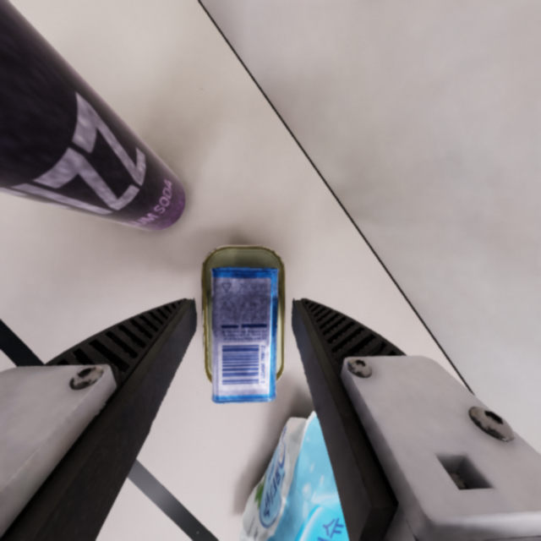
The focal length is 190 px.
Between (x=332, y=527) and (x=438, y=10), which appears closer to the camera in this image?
(x=438, y=10)

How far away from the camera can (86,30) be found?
15.3cm

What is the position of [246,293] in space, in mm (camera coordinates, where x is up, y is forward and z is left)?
(-13, 105, 14)

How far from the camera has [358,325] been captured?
9.2 cm

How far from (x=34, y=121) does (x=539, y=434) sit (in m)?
0.358

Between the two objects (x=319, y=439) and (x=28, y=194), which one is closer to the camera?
(x=28, y=194)

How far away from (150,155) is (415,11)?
0.132m

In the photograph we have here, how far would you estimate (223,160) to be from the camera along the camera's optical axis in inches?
6.57

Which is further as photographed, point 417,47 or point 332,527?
point 332,527

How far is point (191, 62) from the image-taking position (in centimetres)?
16.0

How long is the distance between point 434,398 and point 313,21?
16.8 cm

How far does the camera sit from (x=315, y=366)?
7.3cm

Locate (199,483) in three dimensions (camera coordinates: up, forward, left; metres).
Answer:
(-0.211, 0.183, 0.070)

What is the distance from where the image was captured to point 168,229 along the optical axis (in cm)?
16.7

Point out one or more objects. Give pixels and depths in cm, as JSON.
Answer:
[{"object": "small blue box", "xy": [233, 286], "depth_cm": 10.4}]

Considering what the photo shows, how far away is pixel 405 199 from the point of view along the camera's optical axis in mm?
116

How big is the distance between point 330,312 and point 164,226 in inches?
5.76

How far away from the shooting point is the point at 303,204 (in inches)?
6.87
